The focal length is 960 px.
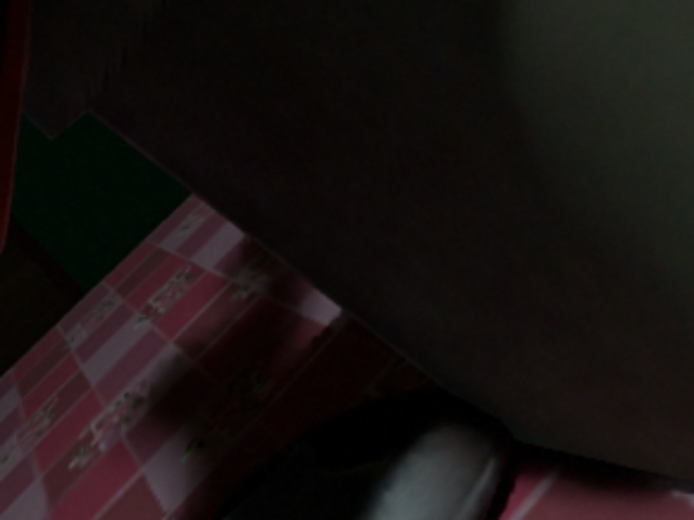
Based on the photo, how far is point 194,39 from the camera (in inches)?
9.92

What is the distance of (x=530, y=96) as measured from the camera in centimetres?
19.4

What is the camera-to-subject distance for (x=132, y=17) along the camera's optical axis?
0.229 m

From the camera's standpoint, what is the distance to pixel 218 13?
23.2 cm

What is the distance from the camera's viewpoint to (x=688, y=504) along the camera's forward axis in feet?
1.092

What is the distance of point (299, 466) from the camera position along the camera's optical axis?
1.378 feet

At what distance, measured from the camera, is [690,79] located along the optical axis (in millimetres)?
184

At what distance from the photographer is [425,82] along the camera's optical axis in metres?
0.206

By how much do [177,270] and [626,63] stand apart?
0.873 metres

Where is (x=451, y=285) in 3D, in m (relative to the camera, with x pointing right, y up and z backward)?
(0.032, -0.007, -0.299)

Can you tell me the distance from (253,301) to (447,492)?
428 mm

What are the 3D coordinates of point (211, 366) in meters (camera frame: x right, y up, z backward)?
(-0.101, -0.078, -0.740)

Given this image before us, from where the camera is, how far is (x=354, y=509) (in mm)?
376

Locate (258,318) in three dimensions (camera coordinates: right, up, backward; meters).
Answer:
(-0.067, -0.043, -0.746)

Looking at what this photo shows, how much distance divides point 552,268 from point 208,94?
0.110 meters
